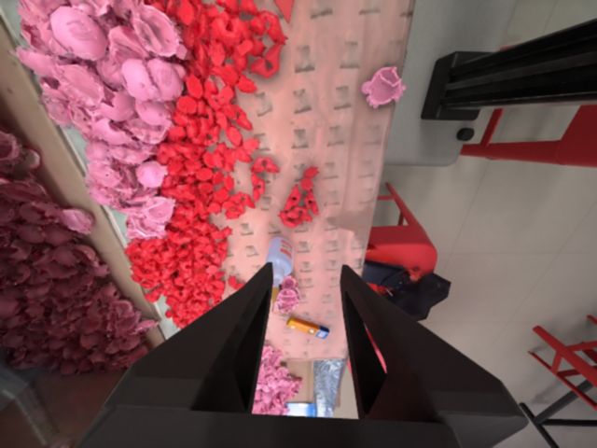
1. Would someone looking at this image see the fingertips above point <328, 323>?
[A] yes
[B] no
A
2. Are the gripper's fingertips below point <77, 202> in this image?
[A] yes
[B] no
A
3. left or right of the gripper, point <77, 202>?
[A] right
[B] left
B
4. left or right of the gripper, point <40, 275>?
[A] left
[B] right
A
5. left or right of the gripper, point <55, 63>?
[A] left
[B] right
A
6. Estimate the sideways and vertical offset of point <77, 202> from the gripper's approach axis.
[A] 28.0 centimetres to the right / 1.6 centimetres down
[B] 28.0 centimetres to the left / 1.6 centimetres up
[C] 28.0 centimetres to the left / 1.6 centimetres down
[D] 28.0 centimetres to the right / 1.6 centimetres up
C
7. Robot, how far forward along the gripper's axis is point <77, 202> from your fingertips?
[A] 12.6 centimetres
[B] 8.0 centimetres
A
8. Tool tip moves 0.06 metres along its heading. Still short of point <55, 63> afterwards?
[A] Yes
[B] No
A
